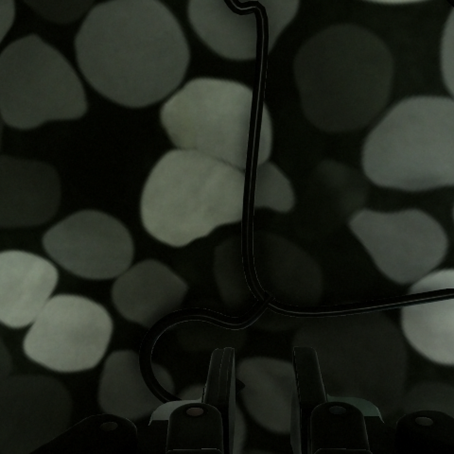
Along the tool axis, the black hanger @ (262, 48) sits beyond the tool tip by thirteen centimetres.
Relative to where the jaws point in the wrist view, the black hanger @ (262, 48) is ten centimetres up.
